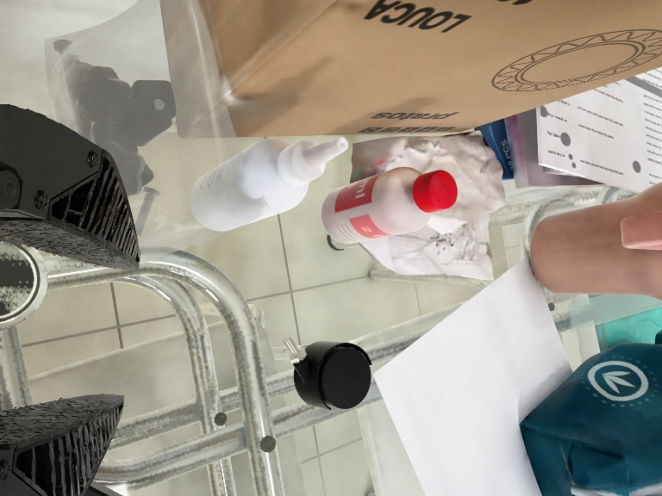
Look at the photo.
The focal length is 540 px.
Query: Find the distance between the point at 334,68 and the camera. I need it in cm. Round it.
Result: In this image, the depth of the point at 334,68 is roughly 26 centimeters.
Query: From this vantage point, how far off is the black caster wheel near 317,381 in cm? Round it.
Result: The image puts the black caster wheel near 317,381 at a depth of 34 centimeters.
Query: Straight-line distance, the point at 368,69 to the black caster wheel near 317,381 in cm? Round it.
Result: Measured in 3D, the distance from the point at 368,69 to the black caster wheel near 317,381 is 19 centimeters.
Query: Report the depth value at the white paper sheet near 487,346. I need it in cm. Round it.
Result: The image puts the white paper sheet near 487,346 at a depth of 47 centimeters.
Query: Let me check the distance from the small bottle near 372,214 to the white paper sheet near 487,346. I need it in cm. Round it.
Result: Between the small bottle near 372,214 and the white paper sheet near 487,346, the distance is 20 centimeters.
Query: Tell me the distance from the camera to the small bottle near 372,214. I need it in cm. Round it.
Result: Seen from the camera, the small bottle near 372,214 lies at a depth of 34 centimeters.
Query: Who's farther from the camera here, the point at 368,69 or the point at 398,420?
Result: Of the point at 368,69 and the point at 398,420, the camera is farther from the point at 398,420.
